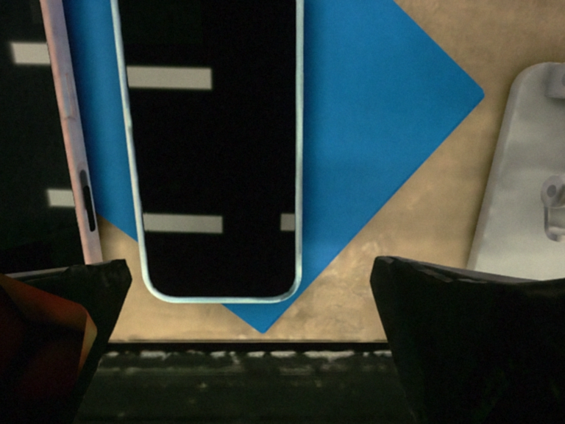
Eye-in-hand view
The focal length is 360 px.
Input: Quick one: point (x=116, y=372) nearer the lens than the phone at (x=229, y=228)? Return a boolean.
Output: False
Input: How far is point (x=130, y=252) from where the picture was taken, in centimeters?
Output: 18.5 centimeters
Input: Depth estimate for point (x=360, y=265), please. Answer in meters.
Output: 0.187 meters
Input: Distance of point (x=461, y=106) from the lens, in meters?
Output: 0.166 meters
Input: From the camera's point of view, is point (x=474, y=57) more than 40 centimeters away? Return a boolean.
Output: False
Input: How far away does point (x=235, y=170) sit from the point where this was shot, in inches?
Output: 6.2 inches
